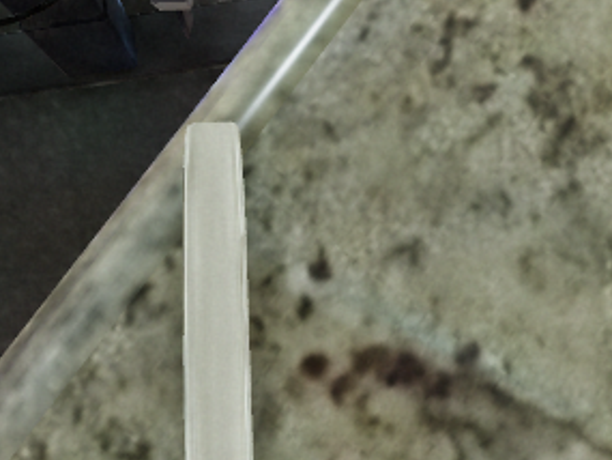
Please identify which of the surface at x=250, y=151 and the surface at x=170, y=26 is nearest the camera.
Of the surface at x=250, y=151 and the surface at x=170, y=26, the shallower in depth is the surface at x=250, y=151.
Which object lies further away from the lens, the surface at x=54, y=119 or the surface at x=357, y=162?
Out of the surface at x=54, y=119 and the surface at x=357, y=162, the one further from the camera is the surface at x=54, y=119.
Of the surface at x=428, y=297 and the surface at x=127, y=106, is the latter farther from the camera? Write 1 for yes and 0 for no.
1
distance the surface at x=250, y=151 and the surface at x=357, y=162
The real-world distance between the surface at x=250, y=151 and the surface at x=357, y=162 is approximately 0.8 inches.
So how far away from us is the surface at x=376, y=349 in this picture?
From where the picture was taken, the surface at x=376, y=349 is about 7.1 inches away.
